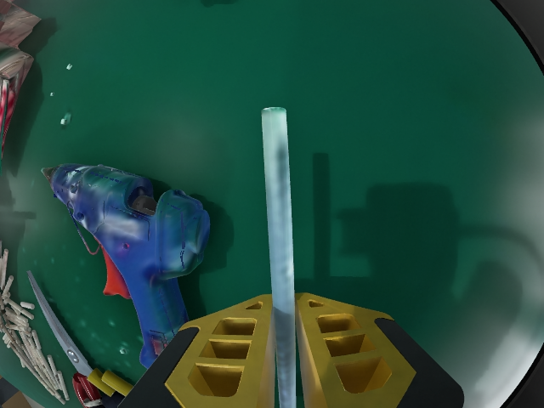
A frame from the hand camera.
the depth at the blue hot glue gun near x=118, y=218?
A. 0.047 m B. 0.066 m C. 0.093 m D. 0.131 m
C
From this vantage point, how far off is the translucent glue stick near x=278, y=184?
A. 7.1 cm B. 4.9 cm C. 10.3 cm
A
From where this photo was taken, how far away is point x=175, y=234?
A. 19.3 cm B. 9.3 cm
B
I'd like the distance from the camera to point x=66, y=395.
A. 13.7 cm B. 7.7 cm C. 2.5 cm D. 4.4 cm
A
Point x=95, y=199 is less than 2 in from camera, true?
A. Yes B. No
B
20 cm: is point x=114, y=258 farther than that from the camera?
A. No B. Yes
A
